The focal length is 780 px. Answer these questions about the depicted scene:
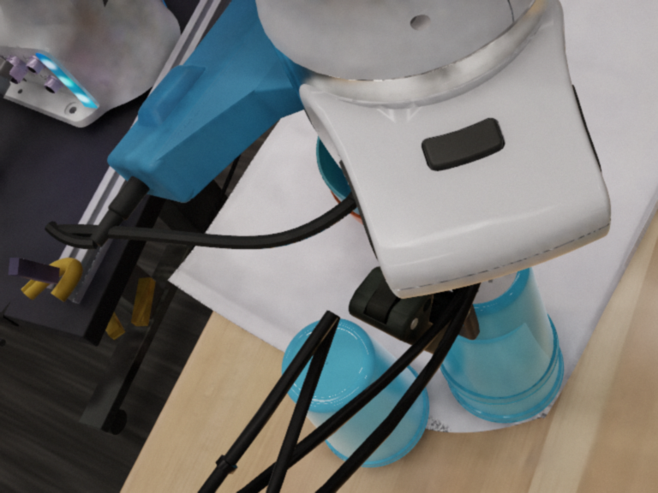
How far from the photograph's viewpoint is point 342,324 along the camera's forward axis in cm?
43.4

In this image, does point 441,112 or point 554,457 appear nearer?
point 441,112

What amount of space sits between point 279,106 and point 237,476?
12.87 inches

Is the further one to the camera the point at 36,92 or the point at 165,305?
the point at 165,305

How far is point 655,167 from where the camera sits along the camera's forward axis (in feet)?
1.795

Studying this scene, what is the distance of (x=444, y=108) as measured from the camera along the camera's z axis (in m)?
0.214

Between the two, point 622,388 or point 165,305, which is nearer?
point 622,388

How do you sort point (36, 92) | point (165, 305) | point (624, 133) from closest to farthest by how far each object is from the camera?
point (624, 133) → point (36, 92) → point (165, 305)

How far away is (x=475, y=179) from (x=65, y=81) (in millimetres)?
633

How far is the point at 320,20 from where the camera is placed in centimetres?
20.1

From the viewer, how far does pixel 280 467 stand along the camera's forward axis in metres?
0.264

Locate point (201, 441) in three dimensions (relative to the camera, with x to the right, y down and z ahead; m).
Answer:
(-0.090, 0.138, 0.555)

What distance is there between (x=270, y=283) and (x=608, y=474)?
0.270 m

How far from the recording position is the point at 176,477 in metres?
0.548

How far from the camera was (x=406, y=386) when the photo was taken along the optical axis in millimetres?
477

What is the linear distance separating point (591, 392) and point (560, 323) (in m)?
0.049

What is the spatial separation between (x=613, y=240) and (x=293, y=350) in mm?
241

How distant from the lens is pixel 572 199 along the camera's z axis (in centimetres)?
20.3

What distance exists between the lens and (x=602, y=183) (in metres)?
0.203

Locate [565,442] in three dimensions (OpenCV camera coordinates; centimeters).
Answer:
(14.6, 12.1, 48.4)

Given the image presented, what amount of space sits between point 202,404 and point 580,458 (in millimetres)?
261

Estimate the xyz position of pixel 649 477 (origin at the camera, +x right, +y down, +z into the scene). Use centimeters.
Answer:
(18.8, 13.6, 46.2)

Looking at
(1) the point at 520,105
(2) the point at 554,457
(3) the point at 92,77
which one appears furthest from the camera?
(3) the point at 92,77
